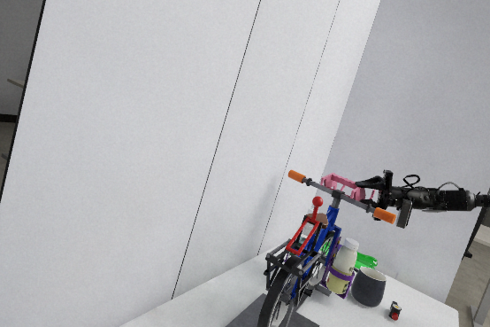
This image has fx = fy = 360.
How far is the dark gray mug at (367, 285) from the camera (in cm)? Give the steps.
True size ~ 11.6 cm
Edges: (364, 305), (370, 268)
Size in the image = sqrt((370 - 364)**2 + (305 - 268)**2) = 37 px
Depth = focal length * true size / size in the image = 360 * 11.6 / 37 = 112.9 cm
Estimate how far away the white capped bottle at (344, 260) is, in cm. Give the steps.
True size ~ 9.4 cm
Edges: (340, 272), (352, 239)
Size in the image = sqrt((352 - 340)**2 + (272 - 239)**2) = 35 px
Depth = focal length * true size / size in the image = 360 * 9.4 / 35 = 96.7 cm
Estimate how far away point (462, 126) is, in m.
1.26
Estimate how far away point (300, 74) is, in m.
1.00
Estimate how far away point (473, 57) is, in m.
1.25
